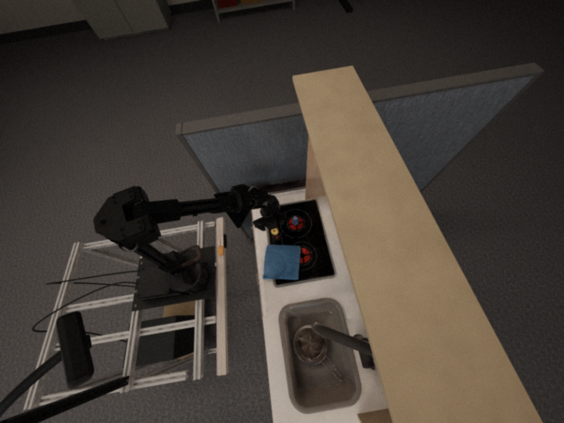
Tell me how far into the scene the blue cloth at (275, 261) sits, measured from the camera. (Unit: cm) 66.1 cm
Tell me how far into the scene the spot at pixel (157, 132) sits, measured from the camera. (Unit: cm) 190.3 cm
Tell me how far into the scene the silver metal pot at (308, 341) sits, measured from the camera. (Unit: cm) 61.8 cm
